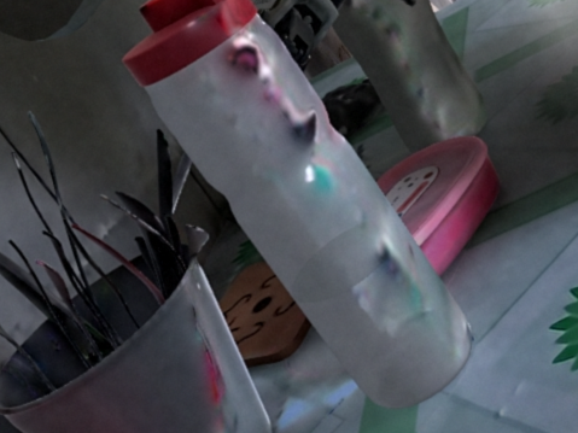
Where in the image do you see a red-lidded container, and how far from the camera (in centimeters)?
(327, 237), 49.9 centimeters

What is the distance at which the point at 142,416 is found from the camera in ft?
1.76

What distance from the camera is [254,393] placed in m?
0.60

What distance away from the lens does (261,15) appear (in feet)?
1.96

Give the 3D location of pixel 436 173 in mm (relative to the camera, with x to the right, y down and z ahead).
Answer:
(114, -33, 705)

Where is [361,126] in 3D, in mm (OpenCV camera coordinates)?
(83, -103, 1043)

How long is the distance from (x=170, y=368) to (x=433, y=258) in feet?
0.68

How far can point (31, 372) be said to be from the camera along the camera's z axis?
2.030 feet

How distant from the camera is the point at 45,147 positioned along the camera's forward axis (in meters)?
0.56

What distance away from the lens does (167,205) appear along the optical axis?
2.002 ft

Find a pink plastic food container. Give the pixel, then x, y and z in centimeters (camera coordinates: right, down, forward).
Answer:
(485, 192), at (14.9, -1.8, 68.5)

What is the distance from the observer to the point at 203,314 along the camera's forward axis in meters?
0.56

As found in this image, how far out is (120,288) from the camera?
64.7cm
